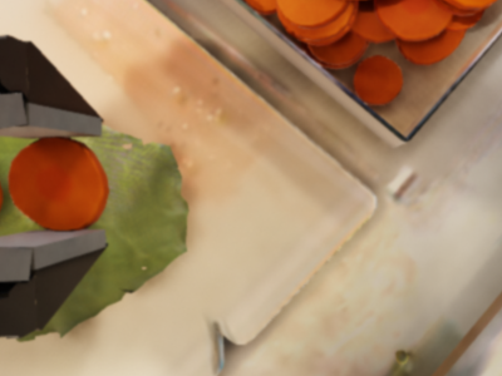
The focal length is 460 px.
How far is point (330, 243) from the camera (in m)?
0.20
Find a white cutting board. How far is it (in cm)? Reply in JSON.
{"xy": [180, 325], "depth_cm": 20.8}
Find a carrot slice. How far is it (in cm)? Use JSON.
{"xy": [37, 176], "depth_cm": 15.6}
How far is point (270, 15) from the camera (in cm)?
20.7
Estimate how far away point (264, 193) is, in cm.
20.3
